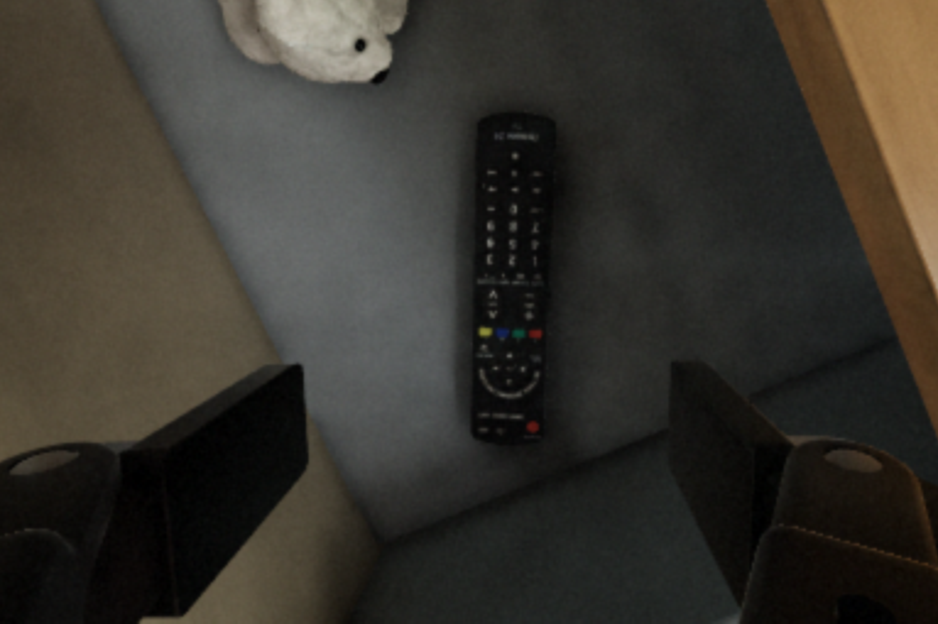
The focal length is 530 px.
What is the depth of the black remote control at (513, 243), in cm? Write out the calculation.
Physical span ≈ 21.2 cm
Endpoints: (509, 445), (516, 112)
Span in the image = √((516 − 509)² + (445 − 112)²) = 333 px
Distance = focal length × physical span ÷ span in the image = 530 × 21.2 ÷ 333 = 33.7 cm
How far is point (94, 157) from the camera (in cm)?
28.9
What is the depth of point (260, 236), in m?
0.360
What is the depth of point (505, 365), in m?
0.339
